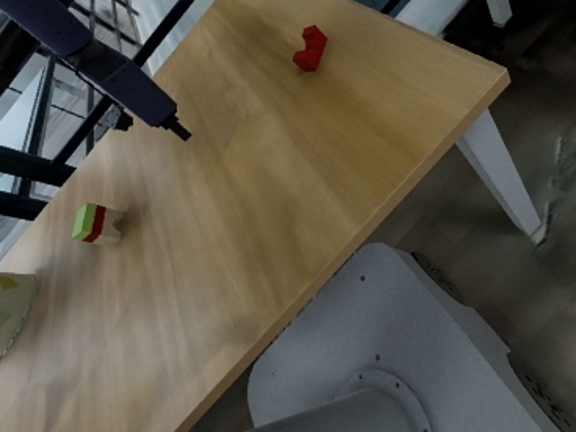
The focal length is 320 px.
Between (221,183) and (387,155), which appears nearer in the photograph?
(387,155)

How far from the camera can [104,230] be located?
0.70 metres

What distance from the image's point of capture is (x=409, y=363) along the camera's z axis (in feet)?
2.24

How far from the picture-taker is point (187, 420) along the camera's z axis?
17.45 inches

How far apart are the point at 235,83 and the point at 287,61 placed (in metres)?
0.13

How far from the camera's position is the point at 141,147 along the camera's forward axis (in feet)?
2.64

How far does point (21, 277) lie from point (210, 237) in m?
0.61

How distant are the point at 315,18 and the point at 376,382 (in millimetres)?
719

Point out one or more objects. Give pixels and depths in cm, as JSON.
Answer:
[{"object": "red arch block", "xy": [306, 55], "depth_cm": 44.1}]

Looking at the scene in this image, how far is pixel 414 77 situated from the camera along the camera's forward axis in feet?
1.08

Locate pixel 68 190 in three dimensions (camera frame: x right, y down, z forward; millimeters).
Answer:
(-547, -91, 1036)

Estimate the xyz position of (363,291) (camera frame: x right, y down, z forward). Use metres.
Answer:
(0.191, 0.174, 0.799)

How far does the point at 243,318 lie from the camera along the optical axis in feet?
1.38

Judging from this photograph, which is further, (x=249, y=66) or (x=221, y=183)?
(x=249, y=66)

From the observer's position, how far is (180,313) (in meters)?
0.51

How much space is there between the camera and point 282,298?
385 mm

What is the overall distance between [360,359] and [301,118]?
0.57m
